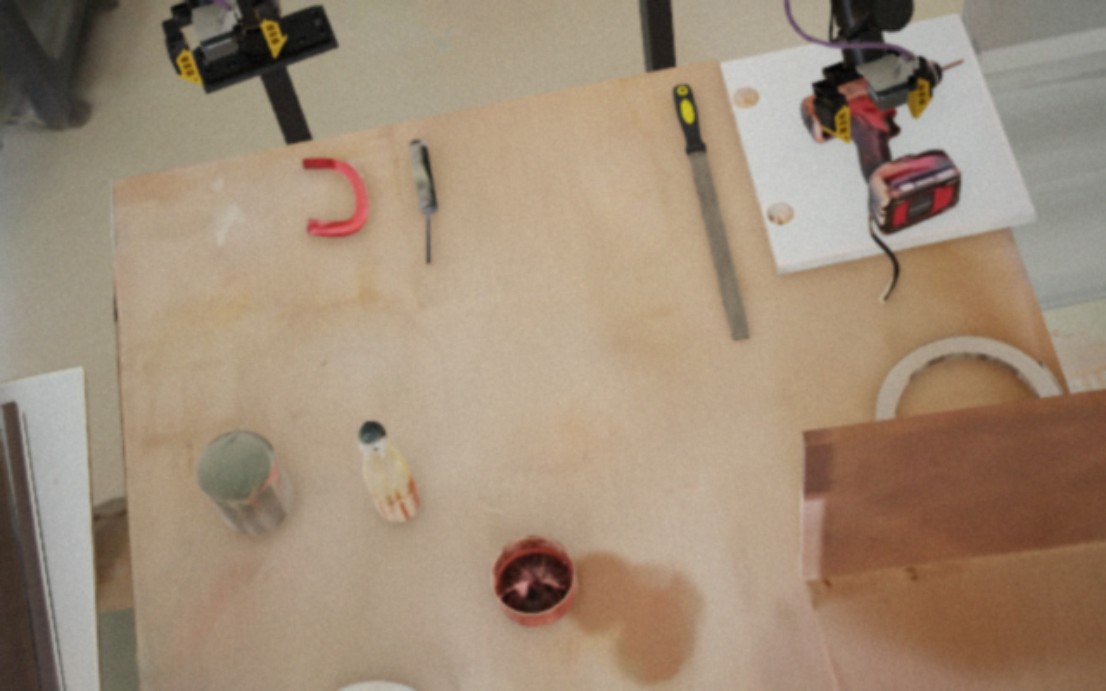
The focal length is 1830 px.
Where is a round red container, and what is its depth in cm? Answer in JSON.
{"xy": [522, 593], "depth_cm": 226.0}
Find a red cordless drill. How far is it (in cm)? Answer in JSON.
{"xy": [939, 180], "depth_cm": 239.2}
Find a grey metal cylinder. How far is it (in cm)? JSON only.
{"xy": [254, 510], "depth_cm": 228.8}
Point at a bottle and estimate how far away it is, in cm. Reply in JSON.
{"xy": [387, 465], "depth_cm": 221.4}
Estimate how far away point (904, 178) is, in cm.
239.6
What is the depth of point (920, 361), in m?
2.358
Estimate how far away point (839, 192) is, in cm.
249.8
